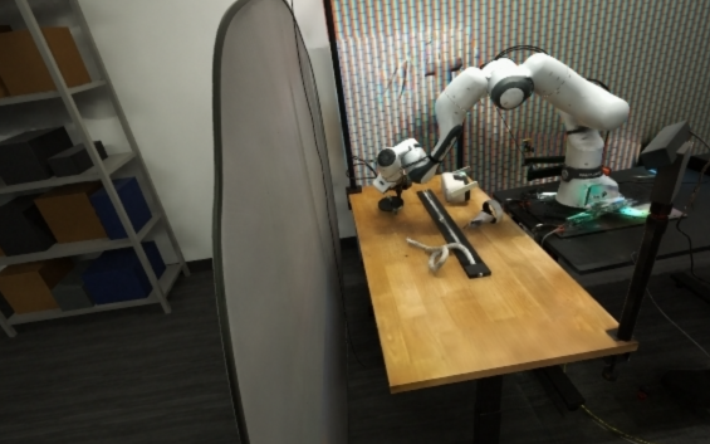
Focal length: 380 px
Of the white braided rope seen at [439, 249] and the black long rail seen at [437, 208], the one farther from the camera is the black long rail.
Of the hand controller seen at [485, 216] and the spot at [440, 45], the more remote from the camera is the spot at [440, 45].
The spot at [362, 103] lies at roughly 6.6 feet from the camera.
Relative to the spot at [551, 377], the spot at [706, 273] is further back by 1.8 feet.
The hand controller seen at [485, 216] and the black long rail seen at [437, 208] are 0.7 feet apart.
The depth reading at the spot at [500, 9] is 6.2 feet.
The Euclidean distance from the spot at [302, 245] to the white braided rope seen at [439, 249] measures 1.6 feet.
